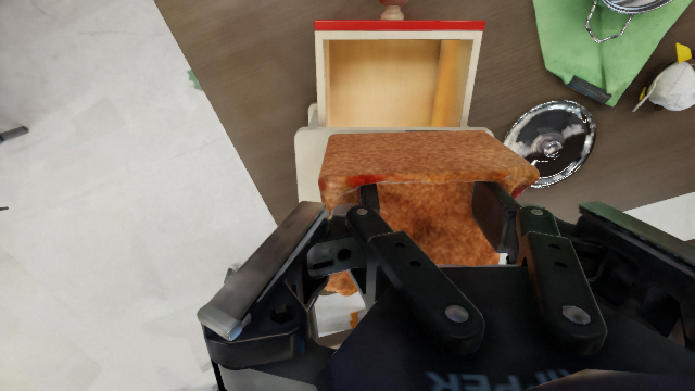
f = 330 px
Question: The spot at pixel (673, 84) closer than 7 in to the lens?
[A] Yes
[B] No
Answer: B

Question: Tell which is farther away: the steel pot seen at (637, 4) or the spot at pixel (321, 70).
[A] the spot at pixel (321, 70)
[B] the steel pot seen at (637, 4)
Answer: B

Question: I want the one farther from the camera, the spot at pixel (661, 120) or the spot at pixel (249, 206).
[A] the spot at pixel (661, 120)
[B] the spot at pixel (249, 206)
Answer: B

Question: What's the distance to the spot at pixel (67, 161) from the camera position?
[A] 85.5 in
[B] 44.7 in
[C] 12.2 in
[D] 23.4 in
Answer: B

